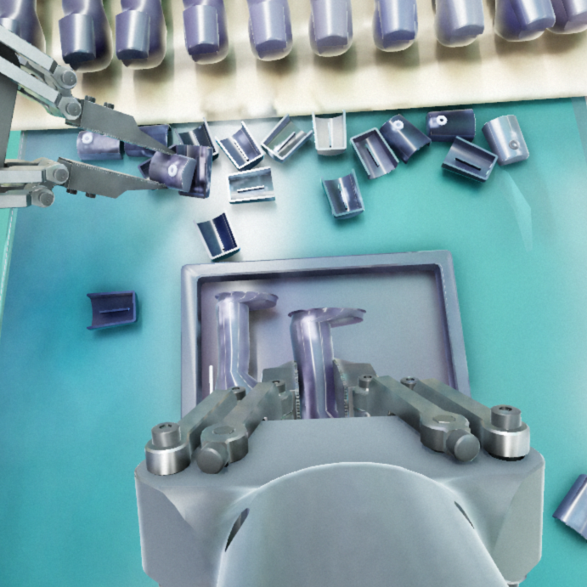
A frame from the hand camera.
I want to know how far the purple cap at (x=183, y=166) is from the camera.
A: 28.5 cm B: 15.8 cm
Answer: A
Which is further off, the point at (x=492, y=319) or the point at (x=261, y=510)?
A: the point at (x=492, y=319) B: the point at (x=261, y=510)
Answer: A
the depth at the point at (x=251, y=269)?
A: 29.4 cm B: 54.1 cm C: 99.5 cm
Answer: A
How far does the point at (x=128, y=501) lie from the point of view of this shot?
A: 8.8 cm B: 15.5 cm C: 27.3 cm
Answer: C
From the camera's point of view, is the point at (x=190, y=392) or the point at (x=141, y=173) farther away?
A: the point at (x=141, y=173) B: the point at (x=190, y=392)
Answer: A
